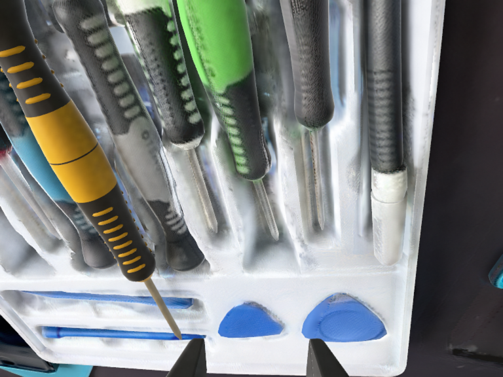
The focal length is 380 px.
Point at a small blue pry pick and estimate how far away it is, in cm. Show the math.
Location: (248, 321)
Edge pixels: (222, 320), (276, 320)
Size in pixels = 276 - 222 = 54 px
True size ≈ 2.3 cm
Depth = focal length * true size / size in pixels = 380 * 2.3 / 54 = 16.2 cm
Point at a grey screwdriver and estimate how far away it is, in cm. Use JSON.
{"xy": [86, 37], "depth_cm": 9.2}
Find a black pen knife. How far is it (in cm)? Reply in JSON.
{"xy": [388, 52], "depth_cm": 8.9}
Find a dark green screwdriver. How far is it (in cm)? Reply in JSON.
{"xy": [306, 29], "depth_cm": 8.4}
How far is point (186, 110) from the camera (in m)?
0.106
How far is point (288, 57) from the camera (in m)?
0.101
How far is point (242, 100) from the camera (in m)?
0.098
